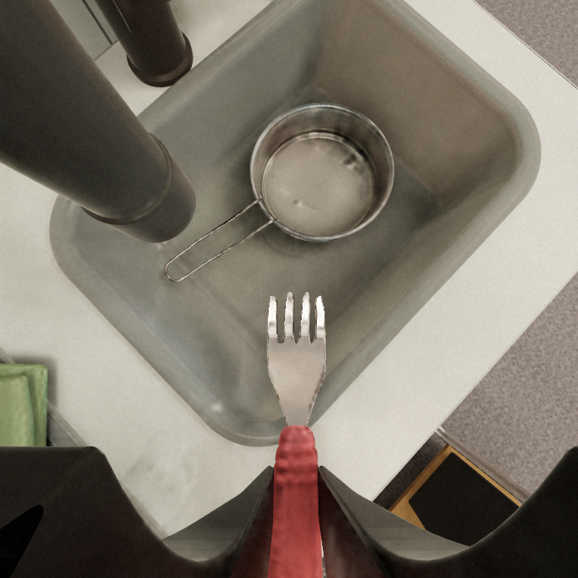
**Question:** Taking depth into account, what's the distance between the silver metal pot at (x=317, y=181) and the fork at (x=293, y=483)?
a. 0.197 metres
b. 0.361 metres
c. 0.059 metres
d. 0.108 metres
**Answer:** a

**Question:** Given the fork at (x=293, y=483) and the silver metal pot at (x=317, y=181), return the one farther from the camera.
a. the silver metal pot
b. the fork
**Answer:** a

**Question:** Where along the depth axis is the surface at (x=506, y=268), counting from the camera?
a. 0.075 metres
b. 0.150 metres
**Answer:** b

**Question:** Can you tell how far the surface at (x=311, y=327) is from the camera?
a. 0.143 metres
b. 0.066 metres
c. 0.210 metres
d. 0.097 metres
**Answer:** c

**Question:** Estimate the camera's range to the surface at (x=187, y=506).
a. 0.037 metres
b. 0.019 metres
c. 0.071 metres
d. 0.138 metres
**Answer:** d

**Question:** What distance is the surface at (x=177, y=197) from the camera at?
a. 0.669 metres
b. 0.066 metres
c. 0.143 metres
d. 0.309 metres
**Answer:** b

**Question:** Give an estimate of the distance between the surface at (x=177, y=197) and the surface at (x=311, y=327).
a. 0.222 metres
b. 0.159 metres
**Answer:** b

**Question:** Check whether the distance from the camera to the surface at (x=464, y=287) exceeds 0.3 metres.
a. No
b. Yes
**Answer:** a

